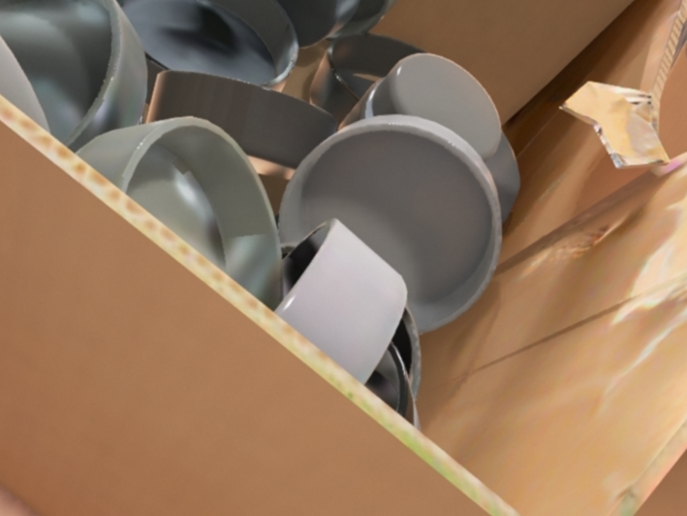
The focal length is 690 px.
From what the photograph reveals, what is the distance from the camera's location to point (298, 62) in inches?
18.66

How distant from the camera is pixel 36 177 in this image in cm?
12.2

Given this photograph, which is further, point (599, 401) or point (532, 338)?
point (532, 338)

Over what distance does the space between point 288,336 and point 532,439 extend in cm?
11.3

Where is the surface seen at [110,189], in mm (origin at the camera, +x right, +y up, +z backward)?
(-41, 12, -120)

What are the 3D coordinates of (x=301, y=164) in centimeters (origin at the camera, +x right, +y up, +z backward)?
(-1.8, 4.0, -29.7)

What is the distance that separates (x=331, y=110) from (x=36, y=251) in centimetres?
30.0

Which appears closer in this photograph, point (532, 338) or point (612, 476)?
point (612, 476)

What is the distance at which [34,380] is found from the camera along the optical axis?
182 millimetres

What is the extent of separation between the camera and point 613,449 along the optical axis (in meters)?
0.172

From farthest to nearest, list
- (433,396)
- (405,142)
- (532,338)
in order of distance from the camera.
(405,142) → (433,396) → (532,338)

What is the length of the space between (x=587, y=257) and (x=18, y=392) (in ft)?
0.635

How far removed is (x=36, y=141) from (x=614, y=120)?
0.226 meters

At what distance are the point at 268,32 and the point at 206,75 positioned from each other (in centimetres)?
16.5

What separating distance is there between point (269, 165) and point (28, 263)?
0.196 metres

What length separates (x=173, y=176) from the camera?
0.802ft

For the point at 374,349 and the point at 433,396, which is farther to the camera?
the point at 433,396

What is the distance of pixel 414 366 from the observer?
280mm

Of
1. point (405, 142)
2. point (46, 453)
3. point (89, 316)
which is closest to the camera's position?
point (89, 316)

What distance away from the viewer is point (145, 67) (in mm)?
255

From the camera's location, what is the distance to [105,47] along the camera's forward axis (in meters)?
0.262

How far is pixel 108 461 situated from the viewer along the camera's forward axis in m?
0.194

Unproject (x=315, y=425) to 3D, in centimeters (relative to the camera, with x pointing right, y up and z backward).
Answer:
(-0.5, -3.2, -13.3)
